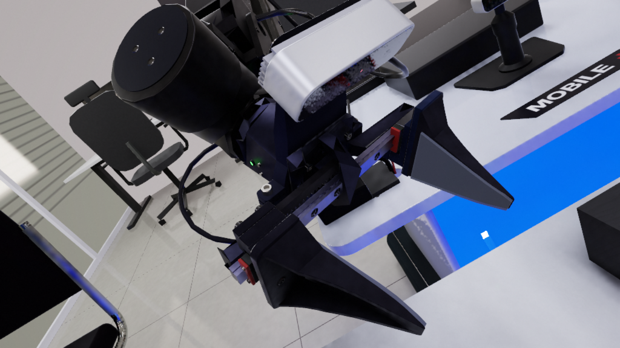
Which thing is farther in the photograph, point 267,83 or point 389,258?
point 389,258

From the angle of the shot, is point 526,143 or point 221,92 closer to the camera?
point 221,92

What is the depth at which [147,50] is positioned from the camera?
0.188m

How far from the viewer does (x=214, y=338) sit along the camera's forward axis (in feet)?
4.917

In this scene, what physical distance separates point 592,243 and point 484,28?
0.432 metres

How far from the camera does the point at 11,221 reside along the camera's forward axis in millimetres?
924

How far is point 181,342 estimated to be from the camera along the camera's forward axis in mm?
1594

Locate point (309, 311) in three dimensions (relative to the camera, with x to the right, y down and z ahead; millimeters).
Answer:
(-1, 534, 1334)

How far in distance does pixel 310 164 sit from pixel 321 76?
0.247 ft

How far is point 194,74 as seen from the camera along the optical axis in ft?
0.588

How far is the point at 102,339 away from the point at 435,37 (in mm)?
1148

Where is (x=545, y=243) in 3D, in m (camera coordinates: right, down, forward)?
(0.173, 0.051, 0.253)

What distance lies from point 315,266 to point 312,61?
9.0cm

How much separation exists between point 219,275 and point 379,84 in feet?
4.995

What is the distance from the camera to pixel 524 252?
0.841 feet

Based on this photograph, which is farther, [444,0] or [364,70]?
[444,0]

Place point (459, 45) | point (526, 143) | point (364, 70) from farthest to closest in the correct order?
point (459, 45) → point (526, 143) → point (364, 70)

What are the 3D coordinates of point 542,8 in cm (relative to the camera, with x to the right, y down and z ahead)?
(40.4, -28.7, 59.7)

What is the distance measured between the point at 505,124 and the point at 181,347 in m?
1.660

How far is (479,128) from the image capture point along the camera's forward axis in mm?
416

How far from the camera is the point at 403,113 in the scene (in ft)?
0.807

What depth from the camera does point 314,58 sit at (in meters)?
0.130

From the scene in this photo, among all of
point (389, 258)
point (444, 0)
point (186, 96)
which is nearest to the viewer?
point (186, 96)
